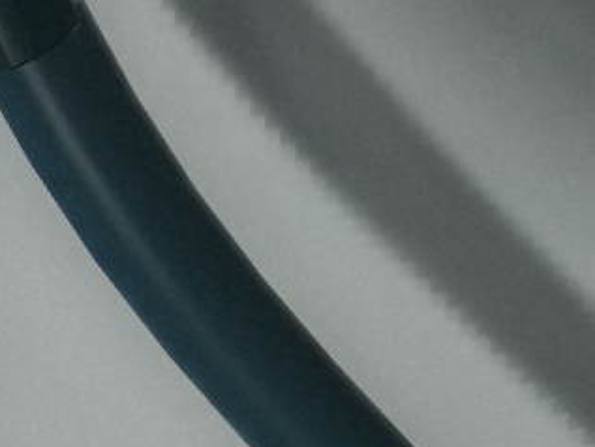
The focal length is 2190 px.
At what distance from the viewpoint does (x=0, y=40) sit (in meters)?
0.139

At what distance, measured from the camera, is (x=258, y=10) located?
172mm

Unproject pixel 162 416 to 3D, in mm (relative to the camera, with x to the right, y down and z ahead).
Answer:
(-12, 17, 192)

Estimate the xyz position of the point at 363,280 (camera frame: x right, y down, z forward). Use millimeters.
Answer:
(5, 5, 186)

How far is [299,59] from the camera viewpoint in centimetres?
17.4

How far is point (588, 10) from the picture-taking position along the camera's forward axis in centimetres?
17.3

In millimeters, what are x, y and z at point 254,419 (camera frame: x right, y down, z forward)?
(-3, 13, 151)

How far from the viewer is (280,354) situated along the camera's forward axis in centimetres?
15.0

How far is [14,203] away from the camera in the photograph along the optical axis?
0.180 m

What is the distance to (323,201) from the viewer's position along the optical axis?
18.1 cm

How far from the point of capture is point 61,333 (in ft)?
0.613

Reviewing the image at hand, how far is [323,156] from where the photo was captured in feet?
0.587
